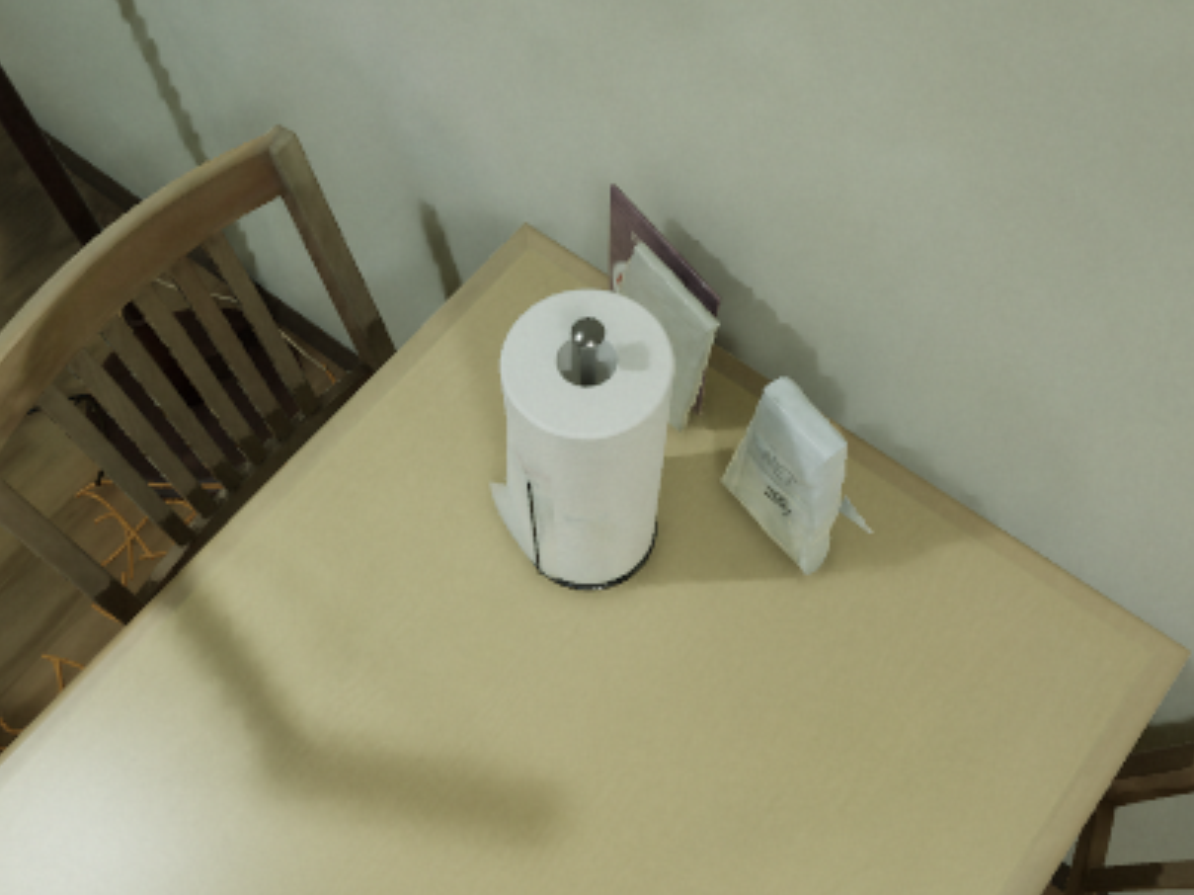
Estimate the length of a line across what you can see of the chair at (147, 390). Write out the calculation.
Real size ≈ 46.3 cm
Edges: (8, 533), (328, 206)
Apparent size = √((328 − 8)² + (533 − 206)²) = 458 px
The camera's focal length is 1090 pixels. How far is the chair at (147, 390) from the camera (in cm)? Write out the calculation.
Distance = focal length × real size ÷ apparent size = 1090 × 46.3 ÷ 458 = 110.2 cm
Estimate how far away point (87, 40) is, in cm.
158.3
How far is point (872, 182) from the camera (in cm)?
78.5
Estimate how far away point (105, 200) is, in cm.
214.8
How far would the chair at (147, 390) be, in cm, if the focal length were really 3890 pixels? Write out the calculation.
Distance = focal length × real size ÷ apparent size = 3890 × 46.3 ÷ 458 = 393.2 cm
